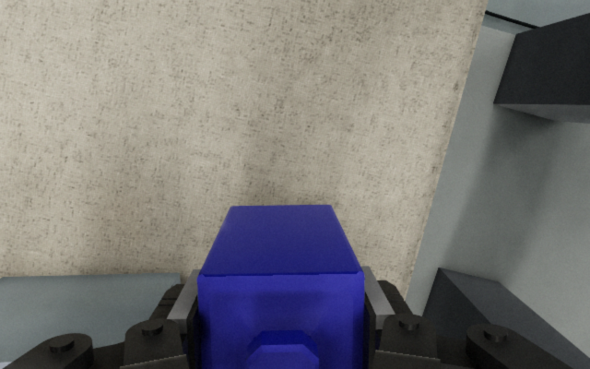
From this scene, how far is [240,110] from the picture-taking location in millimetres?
211

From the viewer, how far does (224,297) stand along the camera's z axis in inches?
4.48

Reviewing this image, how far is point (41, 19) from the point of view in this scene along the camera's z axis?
0.20 m

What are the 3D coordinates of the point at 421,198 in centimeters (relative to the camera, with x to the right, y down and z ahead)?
(6.3, 0.7, 22.2)

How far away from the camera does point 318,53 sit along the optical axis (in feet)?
0.68

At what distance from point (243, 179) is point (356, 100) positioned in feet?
0.22

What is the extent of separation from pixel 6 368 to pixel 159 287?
118 mm

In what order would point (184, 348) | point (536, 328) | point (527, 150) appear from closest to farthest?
point (184, 348), point (536, 328), point (527, 150)

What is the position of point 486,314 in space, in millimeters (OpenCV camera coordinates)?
(326, 220, 755)

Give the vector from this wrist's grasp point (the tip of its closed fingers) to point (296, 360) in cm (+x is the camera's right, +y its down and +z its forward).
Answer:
(0.5, 0.2, -4.5)

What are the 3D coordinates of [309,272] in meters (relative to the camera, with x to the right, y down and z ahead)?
(0.004, 0.023, 0.117)

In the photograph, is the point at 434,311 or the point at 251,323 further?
the point at 434,311

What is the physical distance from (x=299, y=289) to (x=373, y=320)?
0.02 meters

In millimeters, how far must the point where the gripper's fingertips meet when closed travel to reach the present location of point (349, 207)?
86

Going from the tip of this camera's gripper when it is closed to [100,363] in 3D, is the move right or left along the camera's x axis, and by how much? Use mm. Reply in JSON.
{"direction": "left", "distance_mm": 40}

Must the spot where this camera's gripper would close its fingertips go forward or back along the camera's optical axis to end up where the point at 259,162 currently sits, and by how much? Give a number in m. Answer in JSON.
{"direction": "forward", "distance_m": 0.070}

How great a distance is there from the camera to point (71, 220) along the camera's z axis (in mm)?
219

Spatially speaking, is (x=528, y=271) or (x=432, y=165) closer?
(x=432, y=165)

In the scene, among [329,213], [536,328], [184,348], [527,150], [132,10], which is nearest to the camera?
[184,348]

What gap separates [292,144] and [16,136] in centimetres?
13.1

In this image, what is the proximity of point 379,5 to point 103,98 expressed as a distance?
13.5 centimetres

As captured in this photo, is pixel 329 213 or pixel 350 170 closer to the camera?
pixel 329 213

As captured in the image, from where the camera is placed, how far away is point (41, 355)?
9.4 centimetres

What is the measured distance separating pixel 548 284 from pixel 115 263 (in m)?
1.01

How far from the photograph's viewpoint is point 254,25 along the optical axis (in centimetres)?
20.4

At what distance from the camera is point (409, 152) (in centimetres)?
21.7

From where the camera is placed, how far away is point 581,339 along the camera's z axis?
100.5 centimetres
